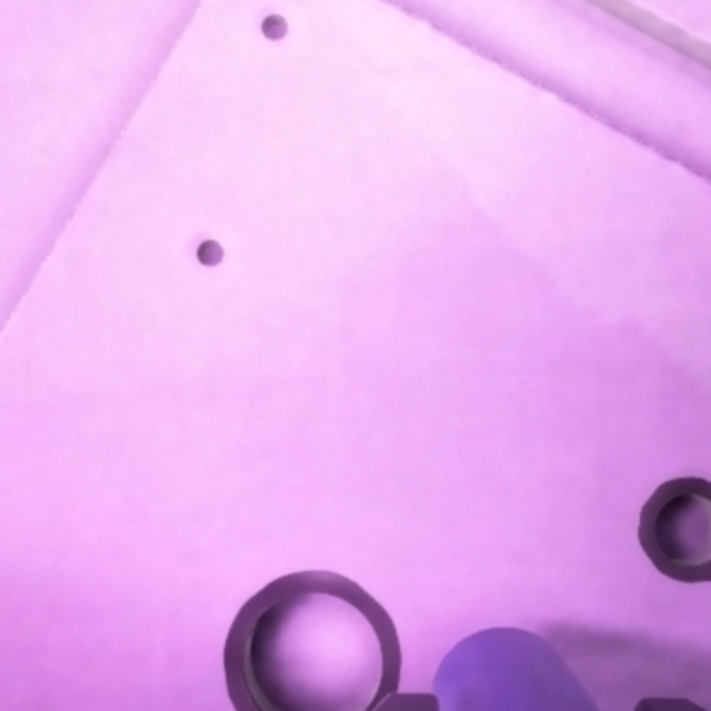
From this vantage point, how far off is the surface at column 651, row 130? 17.2 cm
What's the depth of the surface at column 402, row 582 in this frame? 16.1 cm
How far from the camera would you say the surface at column 119, row 555 is? 16.3 cm
Let me know the depth of the surface at column 153, row 246. 16.5 cm
Depth estimate for the surface at column 331, row 624, please. 16.9 cm
Range to the surface at column 114, row 262? 16.5 cm
